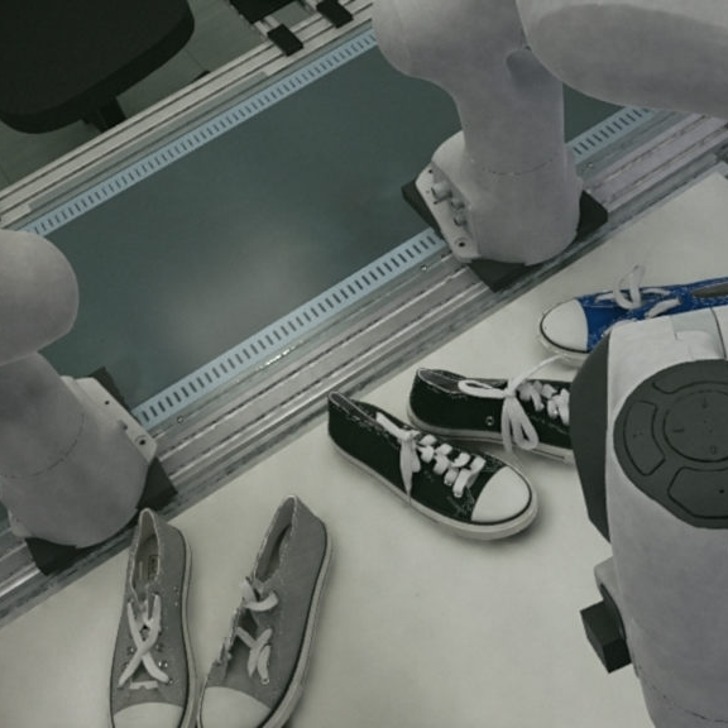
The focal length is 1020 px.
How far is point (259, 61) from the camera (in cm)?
155.1
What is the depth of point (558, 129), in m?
1.09
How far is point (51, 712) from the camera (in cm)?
104.1
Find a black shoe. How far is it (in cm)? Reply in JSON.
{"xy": [420, 470], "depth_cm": 105.8}
